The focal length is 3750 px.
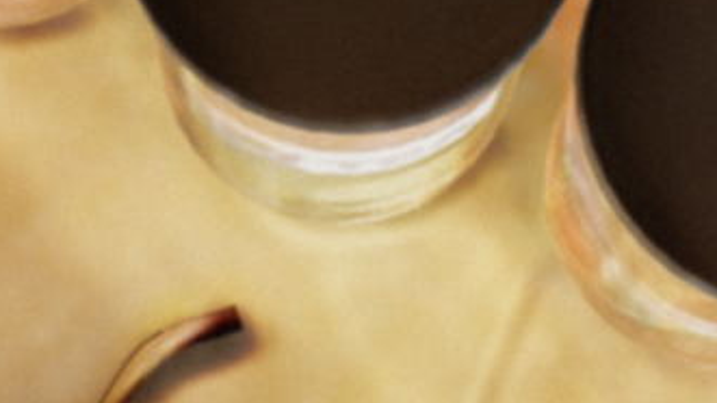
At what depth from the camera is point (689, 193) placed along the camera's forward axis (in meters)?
0.721

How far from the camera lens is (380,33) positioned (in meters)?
0.723

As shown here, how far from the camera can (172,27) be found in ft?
2.371

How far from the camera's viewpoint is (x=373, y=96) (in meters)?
0.722

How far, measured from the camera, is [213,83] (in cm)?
72.6

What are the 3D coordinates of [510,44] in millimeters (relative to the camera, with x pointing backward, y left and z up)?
(-723, -29, 30)

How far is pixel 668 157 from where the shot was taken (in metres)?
0.721

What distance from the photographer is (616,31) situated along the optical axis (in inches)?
28.50

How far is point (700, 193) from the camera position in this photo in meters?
0.721

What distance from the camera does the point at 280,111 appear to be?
723 mm
